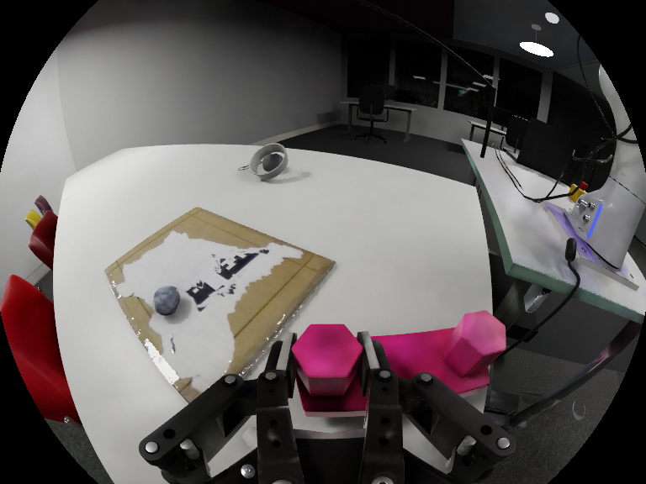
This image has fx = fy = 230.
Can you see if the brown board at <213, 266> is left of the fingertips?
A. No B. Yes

B.

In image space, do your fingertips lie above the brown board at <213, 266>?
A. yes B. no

B.

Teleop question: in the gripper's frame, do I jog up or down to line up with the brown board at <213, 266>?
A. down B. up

B.

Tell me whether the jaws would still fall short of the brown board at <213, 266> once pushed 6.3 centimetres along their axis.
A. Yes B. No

A.

